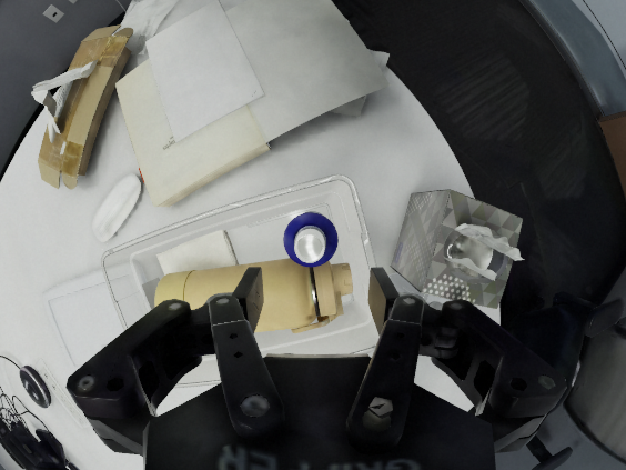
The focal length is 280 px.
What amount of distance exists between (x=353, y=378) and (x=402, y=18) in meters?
1.517

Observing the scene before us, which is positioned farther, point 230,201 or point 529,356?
point 230,201

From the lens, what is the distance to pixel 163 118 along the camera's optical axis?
0.337 metres

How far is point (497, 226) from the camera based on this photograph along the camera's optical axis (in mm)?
263

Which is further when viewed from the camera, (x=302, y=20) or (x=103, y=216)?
(x=103, y=216)

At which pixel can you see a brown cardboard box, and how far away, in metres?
(72, 115), 0.313 metres

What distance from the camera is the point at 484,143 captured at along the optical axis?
107.6 cm

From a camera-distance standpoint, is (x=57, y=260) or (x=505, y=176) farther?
(x=505, y=176)

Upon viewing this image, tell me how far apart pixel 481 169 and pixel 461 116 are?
0.261 m

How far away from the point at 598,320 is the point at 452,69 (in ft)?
3.916

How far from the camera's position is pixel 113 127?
1.241 feet

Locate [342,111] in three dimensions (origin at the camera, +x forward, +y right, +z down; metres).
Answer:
(0.374, 0.043, -0.179)

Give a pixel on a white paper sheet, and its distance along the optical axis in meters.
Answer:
(205, 81), 0.331 meters

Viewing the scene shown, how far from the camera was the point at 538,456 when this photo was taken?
0.530 metres

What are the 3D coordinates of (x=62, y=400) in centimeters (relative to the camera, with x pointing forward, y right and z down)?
(43.6, -68.4, 44.8)

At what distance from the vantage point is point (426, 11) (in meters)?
1.012

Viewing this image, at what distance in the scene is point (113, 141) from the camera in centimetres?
38.1

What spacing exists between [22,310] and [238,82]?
769mm

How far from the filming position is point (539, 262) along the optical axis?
112.7cm
